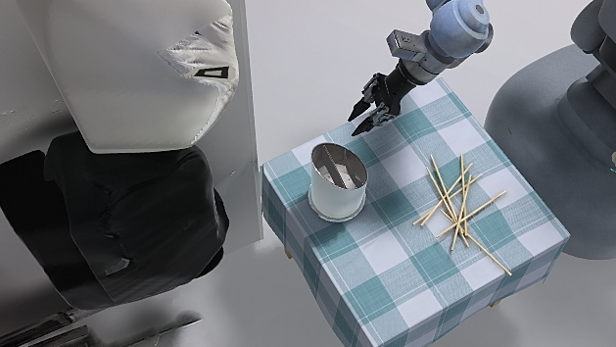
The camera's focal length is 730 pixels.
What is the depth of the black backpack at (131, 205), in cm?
131.2
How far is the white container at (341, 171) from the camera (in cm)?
154.0
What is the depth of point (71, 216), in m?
1.244
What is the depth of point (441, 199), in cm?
154.4
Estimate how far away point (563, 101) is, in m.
1.820
